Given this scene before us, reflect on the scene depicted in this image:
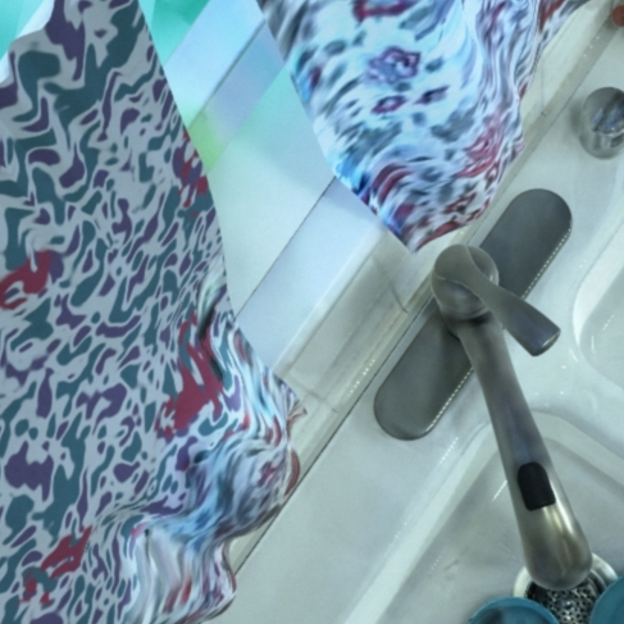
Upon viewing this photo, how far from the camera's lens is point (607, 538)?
1.27 meters

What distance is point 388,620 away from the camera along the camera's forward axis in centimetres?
128.1

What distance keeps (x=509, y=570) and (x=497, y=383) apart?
400 mm

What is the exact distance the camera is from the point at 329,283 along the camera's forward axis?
2.574ft

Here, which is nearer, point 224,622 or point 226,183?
point 226,183

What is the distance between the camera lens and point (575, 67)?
3.821 feet

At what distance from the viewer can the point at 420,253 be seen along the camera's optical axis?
3.536 ft

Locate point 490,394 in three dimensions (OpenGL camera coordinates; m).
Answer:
(0.134, -0.062, -0.946)

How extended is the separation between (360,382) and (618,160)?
30.7 cm

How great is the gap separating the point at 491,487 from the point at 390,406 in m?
0.23

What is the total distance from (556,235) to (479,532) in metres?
0.34

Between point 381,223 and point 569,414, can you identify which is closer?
point 381,223

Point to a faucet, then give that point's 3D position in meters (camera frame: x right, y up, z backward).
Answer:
[551, 533], at (0.170, -0.158, -0.893)

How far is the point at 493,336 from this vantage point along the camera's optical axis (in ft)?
3.25

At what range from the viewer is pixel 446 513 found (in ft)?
4.09

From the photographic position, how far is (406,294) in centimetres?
112.1

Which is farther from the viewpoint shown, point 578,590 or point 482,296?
point 578,590

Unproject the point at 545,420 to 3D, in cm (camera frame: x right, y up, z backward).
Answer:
(22.0, -10.3, -118.5)
